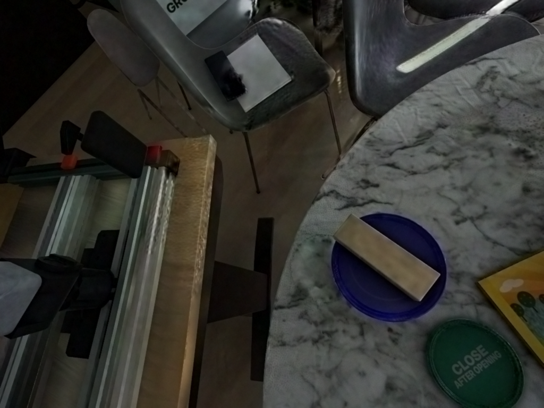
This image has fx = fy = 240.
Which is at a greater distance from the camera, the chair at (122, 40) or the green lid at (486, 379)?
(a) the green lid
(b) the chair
b
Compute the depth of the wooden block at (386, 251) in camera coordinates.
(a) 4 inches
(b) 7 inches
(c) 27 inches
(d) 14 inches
b
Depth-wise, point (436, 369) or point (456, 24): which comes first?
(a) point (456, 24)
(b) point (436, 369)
b
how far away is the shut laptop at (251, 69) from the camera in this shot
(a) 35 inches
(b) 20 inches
a
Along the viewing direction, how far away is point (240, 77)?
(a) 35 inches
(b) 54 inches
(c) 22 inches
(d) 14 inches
a
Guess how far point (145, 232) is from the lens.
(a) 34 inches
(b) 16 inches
b
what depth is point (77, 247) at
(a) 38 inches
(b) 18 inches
b
